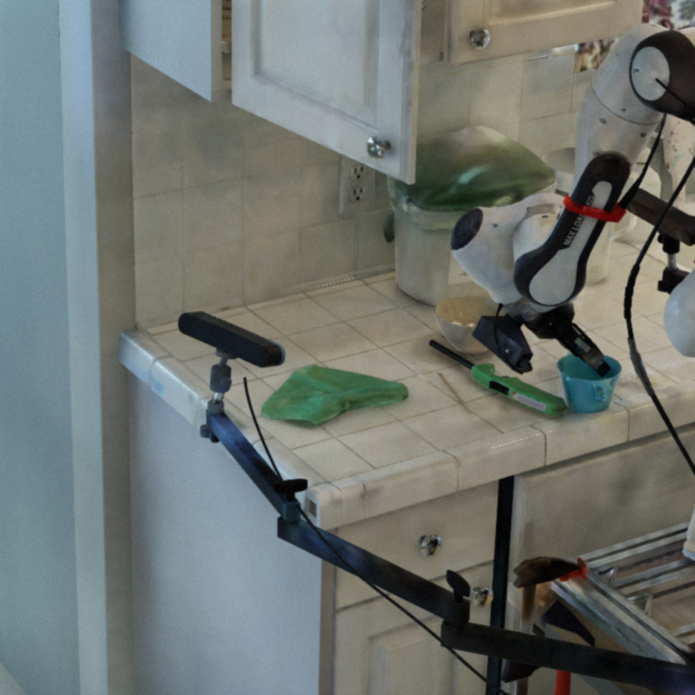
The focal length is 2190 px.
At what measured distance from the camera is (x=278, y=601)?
10.757ft

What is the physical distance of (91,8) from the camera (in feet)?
10.780

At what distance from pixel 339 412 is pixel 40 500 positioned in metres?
0.843

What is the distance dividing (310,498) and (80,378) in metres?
0.691

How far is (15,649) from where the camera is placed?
419.7 centimetres

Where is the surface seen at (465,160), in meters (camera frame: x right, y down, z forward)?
(0.196, -0.311, 3.638)

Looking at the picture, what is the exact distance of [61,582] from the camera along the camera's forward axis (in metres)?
3.911

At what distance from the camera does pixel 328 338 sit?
353.5cm

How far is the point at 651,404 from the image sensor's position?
335.2 cm

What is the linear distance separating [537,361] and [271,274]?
0.487 meters

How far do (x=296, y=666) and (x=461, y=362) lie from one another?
0.546 metres

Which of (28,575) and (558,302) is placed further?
(28,575)

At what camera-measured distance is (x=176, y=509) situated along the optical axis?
3.526 meters

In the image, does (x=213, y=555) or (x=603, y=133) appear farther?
(x=213, y=555)

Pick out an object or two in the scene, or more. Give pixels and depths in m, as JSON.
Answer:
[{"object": "green cloth", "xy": [327, 400], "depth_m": 3.293}, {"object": "green long lighter", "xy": [533, 399], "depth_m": 3.315}, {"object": "container", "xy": [433, 222], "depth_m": 3.546}]

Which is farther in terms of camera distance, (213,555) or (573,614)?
(213,555)

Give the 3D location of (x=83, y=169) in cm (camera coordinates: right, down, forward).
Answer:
(-41.4, -27.9, 343.3)

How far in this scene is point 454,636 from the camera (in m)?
2.525
